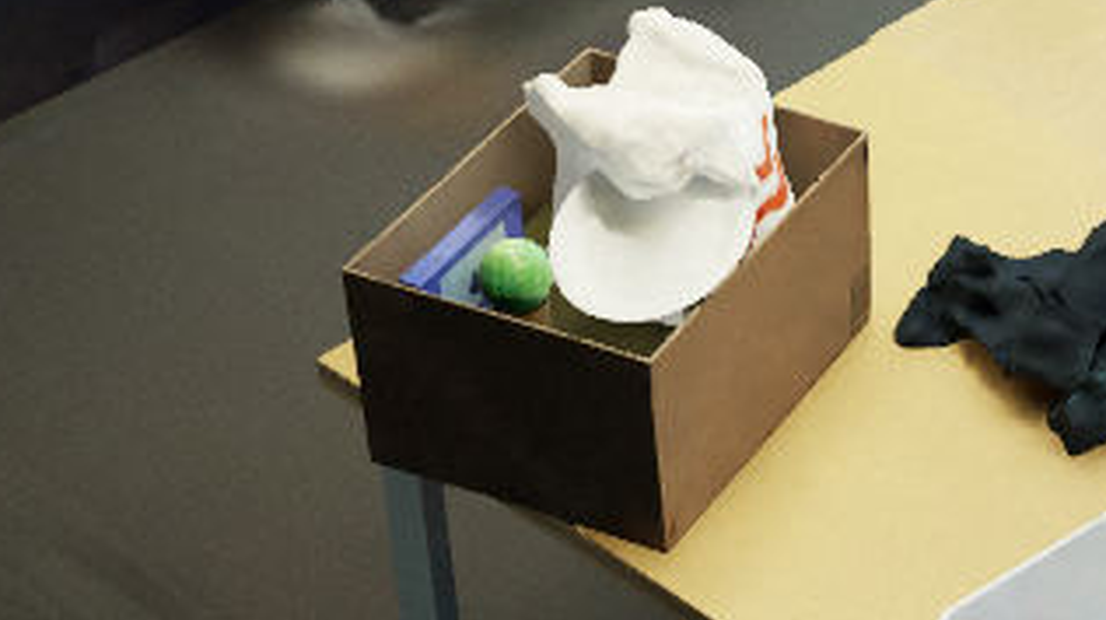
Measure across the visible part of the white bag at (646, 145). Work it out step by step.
Actual size ~ 24.4 cm
Edges: (556, 167), (772, 115)
Size in the image = sqrt((772 - 556)**2 + (167 - 115)**2) = 222 px
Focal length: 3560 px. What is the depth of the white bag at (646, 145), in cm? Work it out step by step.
Depth = focal length * actual size / size in the image = 3560 * 24.4 / 222 = 391.3 cm
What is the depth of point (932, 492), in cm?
388.3
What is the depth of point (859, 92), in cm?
451.0
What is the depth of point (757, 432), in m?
3.92
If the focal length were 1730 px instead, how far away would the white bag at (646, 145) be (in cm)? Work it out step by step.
Depth = focal length * actual size / size in the image = 1730 * 24.4 / 222 = 190.1 cm
